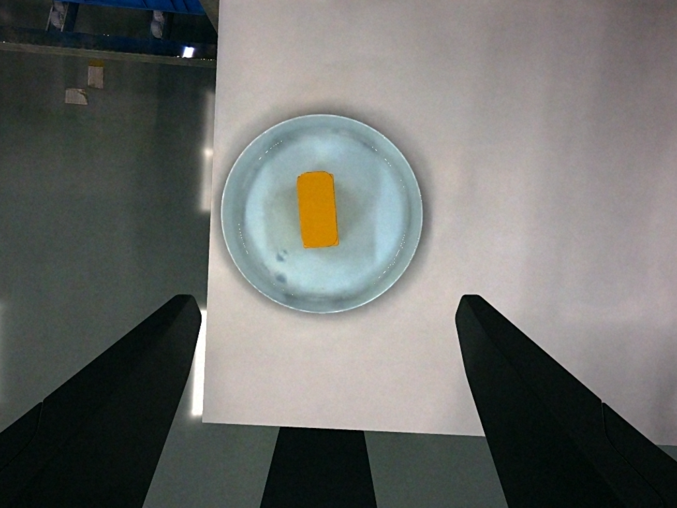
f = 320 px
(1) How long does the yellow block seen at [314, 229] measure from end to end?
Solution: Around 6 centimetres, longest side.
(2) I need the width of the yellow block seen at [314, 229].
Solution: About 3 centimetres.
